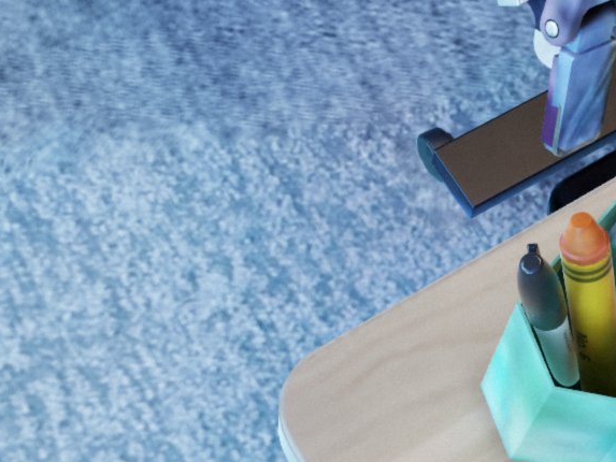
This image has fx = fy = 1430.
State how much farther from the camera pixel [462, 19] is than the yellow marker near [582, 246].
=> 1.02 metres
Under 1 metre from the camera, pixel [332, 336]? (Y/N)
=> N
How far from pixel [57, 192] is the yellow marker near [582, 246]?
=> 0.99 metres
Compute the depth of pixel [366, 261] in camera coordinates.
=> 1.35 metres
